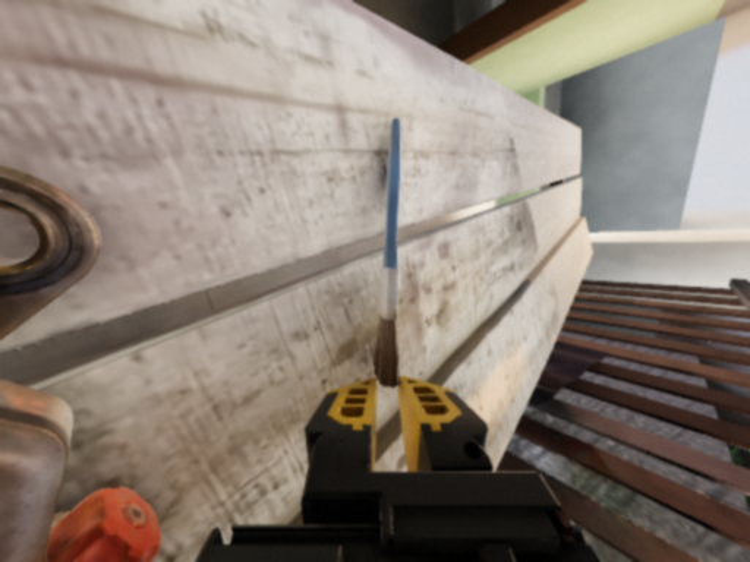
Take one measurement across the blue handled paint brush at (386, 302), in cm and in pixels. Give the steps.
Physical span ≈ 15.4 cm
Endpoints: (386, 386), (388, 149)
Span in pixels = √((388 - 386)² + (386 - 149)²) = 237 px
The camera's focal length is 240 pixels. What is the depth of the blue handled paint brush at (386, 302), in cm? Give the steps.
Distance = focal length · physical span / span in pixels = 240 · 15.4 / 237 = 15.6 cm
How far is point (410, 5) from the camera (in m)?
0.977
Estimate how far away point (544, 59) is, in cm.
108.4
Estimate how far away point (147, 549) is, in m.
0.075
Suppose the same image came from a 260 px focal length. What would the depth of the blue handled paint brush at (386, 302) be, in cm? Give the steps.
Distance = focal length · physical span / span in pixels = 260 · 15.4 / 237 = 16.9 cm
